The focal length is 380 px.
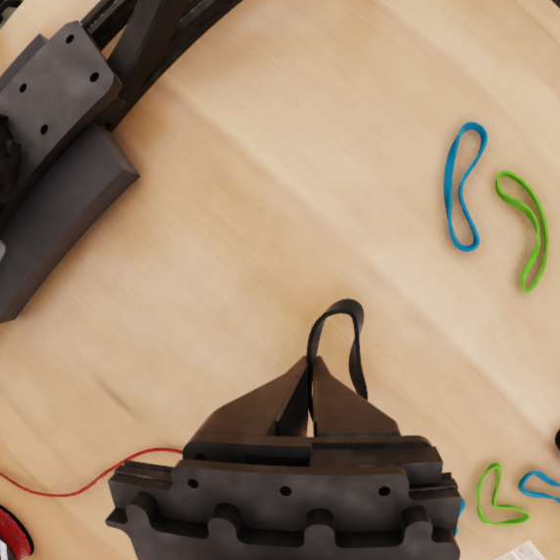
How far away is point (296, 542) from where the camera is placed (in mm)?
65

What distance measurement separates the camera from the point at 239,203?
20.9cm

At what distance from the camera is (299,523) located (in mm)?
69

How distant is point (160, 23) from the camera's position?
0.544ft

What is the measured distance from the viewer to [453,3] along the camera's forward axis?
0.185 meters

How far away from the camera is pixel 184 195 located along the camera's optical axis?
8.34 inches

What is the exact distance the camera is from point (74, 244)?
0.718 feet

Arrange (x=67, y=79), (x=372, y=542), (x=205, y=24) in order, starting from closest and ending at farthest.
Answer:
(x=372, y=542) < (x=67, y=79) < (x=205, y=24)

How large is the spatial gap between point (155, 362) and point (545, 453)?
27.4 centimetres

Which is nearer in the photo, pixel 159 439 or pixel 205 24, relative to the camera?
pixel 205 24

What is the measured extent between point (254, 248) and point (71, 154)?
124mm

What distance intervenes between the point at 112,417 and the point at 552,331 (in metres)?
0.295

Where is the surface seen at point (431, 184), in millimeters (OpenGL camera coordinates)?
(83, 55, -197)

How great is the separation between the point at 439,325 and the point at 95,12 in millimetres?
297

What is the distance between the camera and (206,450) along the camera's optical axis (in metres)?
0.083

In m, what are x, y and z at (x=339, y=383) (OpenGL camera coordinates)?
(0.020, -0.035, -0.123)

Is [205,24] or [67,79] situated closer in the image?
[67,79]

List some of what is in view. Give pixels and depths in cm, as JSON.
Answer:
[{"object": "blue rubber band", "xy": [465, 127], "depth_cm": 18.7}, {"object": "black rubber band", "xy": [356, 367], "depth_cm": 15.2}, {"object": "green rubber band", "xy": [528, 267], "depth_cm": 18.8}]
